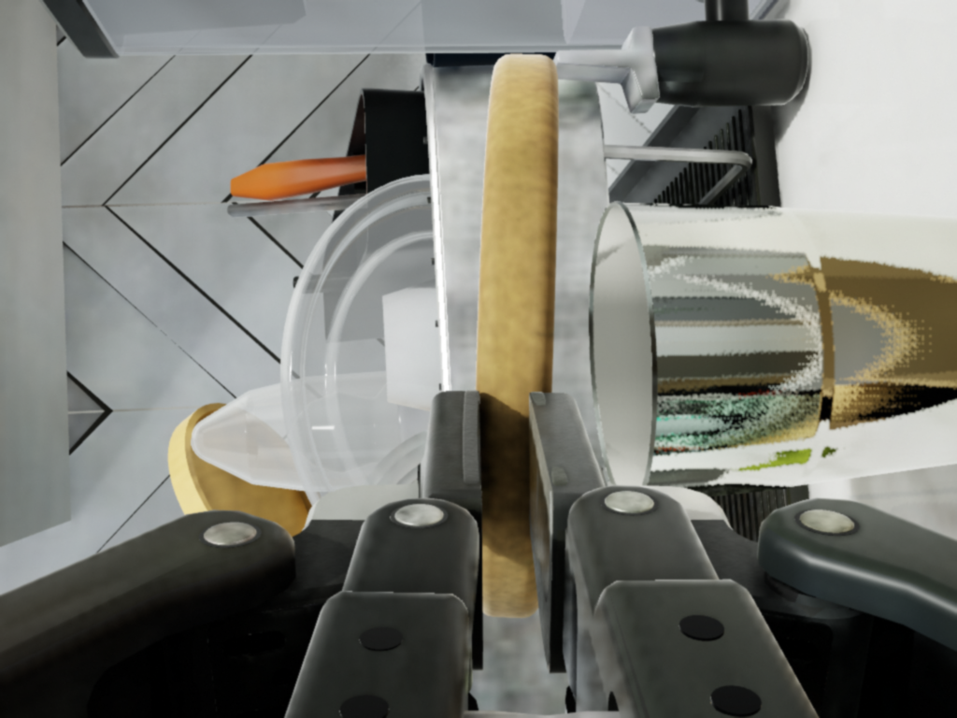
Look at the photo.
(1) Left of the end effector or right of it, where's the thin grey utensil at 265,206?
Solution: Left, I think.
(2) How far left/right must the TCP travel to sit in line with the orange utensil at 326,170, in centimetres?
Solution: Best guess: 7.2 cm to the left.
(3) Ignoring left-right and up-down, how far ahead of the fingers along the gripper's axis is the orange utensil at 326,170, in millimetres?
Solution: It's 354 mm.
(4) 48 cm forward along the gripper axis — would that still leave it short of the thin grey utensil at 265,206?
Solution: No.
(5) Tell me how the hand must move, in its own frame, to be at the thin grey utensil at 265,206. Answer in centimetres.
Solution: You'd move 10.3 cm to the left, 2.2 cm down and 37.1 cm forward.
